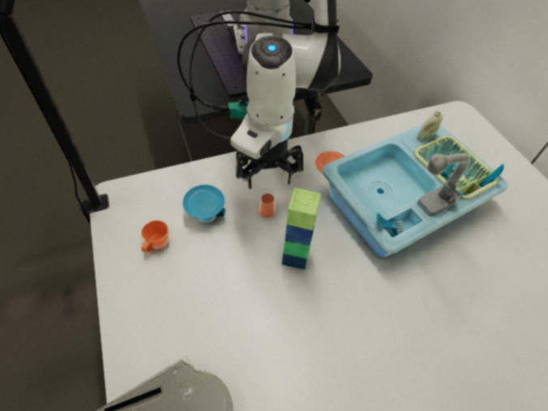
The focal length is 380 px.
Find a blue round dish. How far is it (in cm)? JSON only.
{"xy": [205, 200], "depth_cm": 90.8}
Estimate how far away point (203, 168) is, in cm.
103.0
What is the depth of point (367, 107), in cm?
192.1
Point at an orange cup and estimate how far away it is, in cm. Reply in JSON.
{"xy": [269, 203], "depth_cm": 90.6}
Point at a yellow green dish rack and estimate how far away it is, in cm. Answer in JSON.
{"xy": [470, 189], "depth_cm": 94.0}
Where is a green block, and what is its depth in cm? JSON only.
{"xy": [297, 209], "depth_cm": 70.5}
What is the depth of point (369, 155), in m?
0.985
